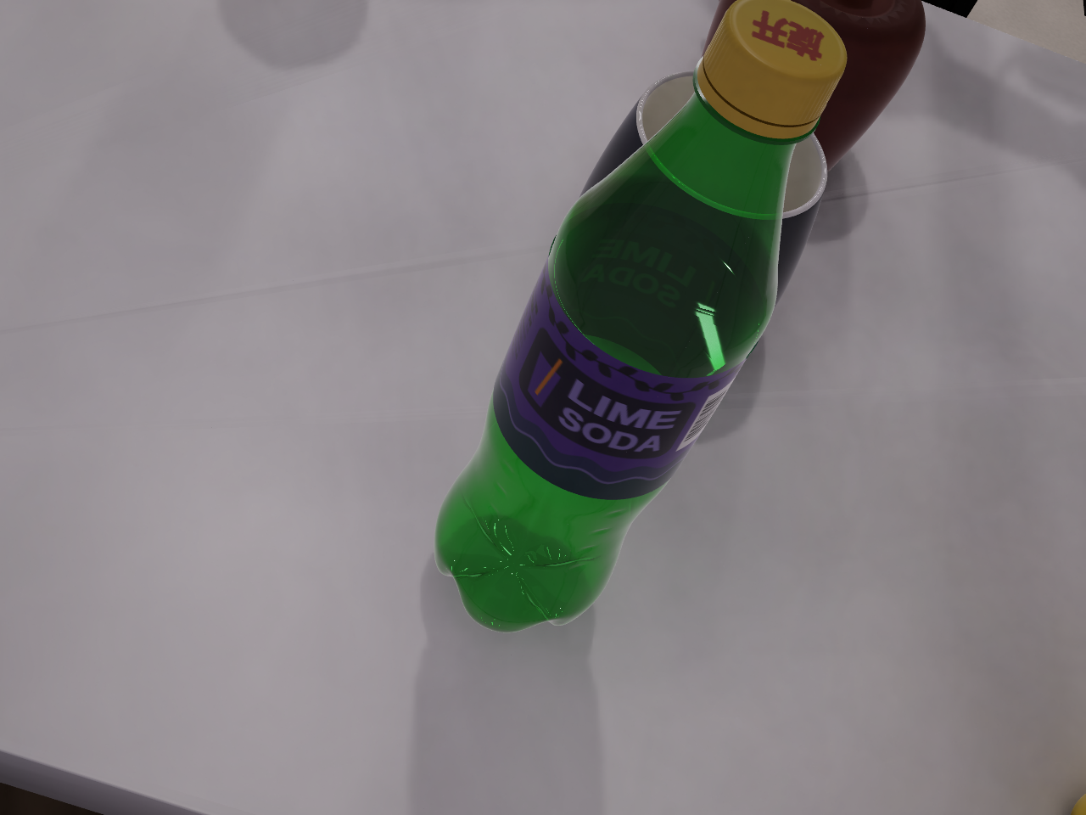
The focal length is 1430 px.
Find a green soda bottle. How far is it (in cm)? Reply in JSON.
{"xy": [575, 359], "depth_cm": 37.5}
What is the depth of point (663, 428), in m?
0.39
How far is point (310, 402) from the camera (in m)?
0.53
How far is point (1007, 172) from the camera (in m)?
0.73
